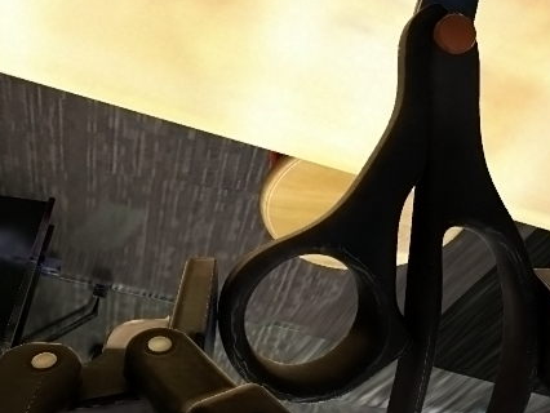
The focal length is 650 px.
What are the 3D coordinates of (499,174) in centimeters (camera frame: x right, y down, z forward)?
(17.5, -2.7, 52.4)

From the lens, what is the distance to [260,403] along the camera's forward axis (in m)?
0.092

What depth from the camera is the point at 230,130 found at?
1.590ft

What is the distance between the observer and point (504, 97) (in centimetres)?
46.2

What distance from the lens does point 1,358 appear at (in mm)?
106

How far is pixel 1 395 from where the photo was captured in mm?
97

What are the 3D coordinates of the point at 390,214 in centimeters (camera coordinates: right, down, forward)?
(2.5, 0.1, 14.7)

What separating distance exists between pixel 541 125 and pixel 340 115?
14.7 centimetres

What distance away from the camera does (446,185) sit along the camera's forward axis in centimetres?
14.6

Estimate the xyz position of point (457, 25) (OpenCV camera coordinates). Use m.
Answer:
(0.041, -0.041, 0.145)

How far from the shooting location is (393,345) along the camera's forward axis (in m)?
0.147

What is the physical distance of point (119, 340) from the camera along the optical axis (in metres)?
0.123

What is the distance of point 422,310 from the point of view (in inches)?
5.76
